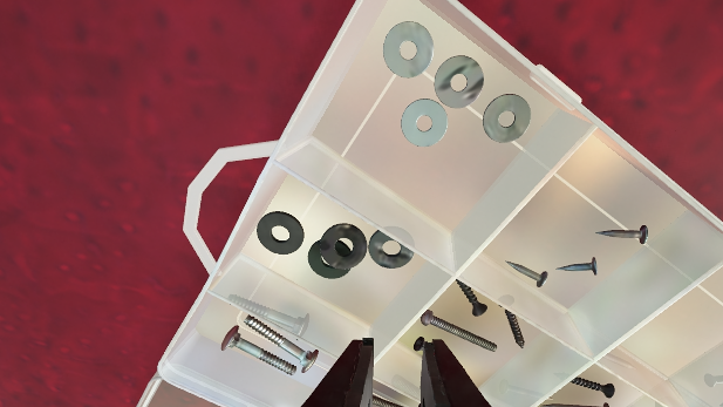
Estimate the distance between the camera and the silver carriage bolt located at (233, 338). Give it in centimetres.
15.4 cm
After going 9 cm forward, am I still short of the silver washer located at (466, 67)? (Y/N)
N
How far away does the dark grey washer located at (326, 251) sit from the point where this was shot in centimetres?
13.8 cm
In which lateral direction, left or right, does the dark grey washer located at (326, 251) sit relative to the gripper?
left
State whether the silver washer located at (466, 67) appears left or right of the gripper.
right
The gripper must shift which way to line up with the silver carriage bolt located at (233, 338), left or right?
left
